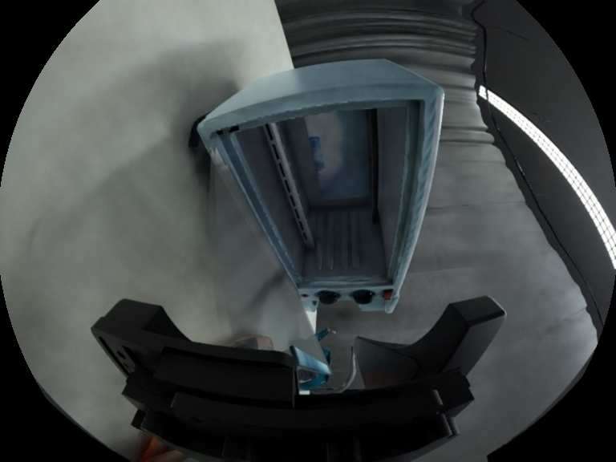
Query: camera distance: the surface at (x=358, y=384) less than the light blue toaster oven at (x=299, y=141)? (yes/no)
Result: No
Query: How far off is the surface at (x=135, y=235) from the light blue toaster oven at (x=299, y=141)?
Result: 10.5 inches
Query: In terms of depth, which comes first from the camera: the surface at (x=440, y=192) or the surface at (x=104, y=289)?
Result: The surface at (x=104, y=289)
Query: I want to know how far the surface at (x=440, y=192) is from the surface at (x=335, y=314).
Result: 38.6 inches
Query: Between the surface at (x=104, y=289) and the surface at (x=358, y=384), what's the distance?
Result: 30.5 inches
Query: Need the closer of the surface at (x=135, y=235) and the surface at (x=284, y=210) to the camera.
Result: The surface at (x=135, y=235)
